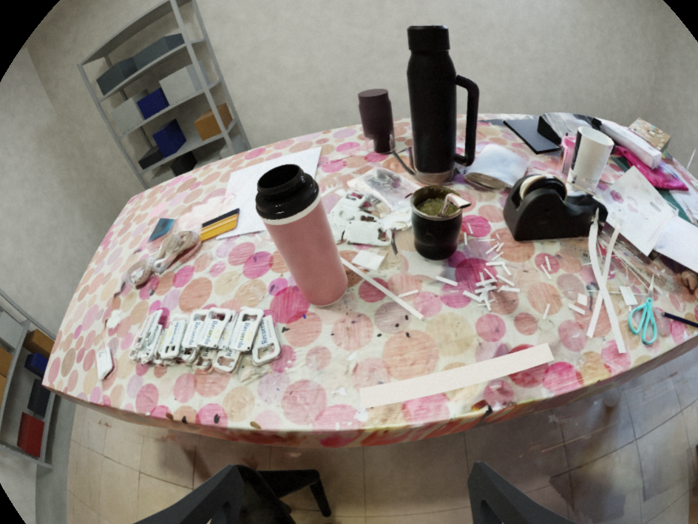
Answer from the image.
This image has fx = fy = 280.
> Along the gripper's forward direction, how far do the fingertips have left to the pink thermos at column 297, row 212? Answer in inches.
9.2 inches
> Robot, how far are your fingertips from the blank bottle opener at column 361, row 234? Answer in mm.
436 millimeters
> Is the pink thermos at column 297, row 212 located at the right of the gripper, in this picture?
no
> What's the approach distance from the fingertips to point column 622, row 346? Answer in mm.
189 millimeters
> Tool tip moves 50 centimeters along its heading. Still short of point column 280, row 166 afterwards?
no
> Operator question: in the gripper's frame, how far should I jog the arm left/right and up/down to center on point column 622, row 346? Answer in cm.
right by 39.1 centimeters, then down by 7.5 centimeters
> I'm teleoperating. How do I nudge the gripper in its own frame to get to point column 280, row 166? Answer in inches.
left by 3.6 inches, then up by 5.5 inches, then forward by 10.4 inches
